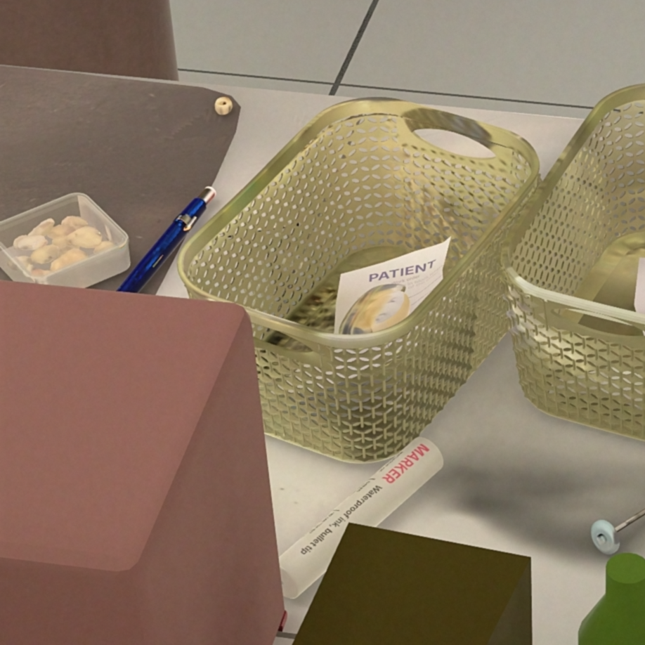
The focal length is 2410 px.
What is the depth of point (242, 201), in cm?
111.1
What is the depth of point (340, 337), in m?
1.023
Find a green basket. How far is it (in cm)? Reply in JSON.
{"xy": [580, 329], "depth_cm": 105.0}
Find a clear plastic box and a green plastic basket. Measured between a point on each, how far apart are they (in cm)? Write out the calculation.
Clear plastic box: at (109, 270), depth ≈ 119.8 cm
Green plastic basket: at (315, 340), depth ≈ 103.1 cm
Gap in the image plane ≈ 11.0 cm
Depth gap = 119.8 − 103.1 = 16.7 cm
Total distance = √(gap in the image plane² + depth gap²) = √(11.0² + 16.7²) = 20.0 cm
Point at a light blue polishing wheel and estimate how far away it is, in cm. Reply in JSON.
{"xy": [603, 542], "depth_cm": 102.4}
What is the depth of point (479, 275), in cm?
108.1
